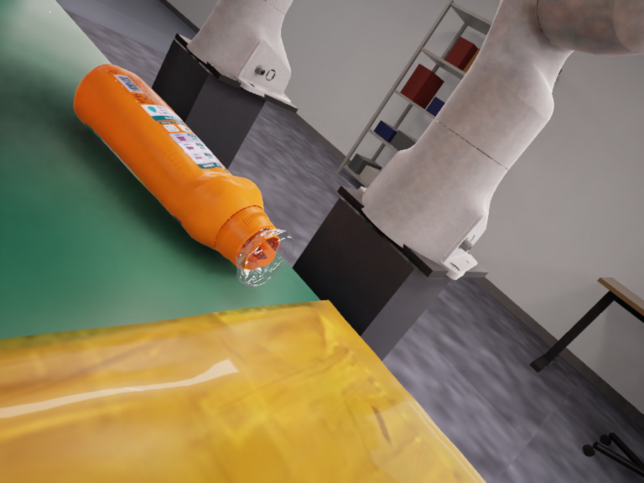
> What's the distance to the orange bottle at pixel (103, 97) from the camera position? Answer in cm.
The orange bottle at pixel (103, 97) lies at roughly 45.9 cm from the camera.
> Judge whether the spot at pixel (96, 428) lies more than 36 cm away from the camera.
no
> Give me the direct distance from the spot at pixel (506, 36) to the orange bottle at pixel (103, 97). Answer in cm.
The orange bottle at pixel (103, 97) lies at a distance from the spot at pixel (506, 36) of about 44.1 cm.
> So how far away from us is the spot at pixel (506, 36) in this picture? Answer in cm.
From the viewpoint of this photo, the spot at pixel (506, 36) is 51.9 cm away.
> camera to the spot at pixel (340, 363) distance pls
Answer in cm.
The spot at pixel (340, 363) has a depth from the camera of 40.4 cm.
